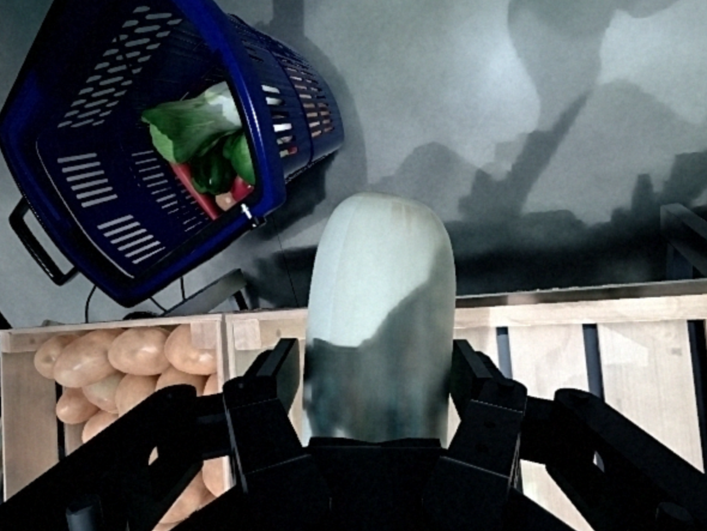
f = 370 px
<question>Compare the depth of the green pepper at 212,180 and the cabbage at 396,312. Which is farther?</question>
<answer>the green pepper</answer>
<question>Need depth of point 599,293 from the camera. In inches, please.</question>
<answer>7.8 in</answer>
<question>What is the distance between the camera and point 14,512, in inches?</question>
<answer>2.5 in</answer>
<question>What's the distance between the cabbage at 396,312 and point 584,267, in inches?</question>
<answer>27.4 in</answer>
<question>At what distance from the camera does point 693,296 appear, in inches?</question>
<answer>10.7 in</answer>
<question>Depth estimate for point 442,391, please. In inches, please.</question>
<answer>4.9 in</answer>
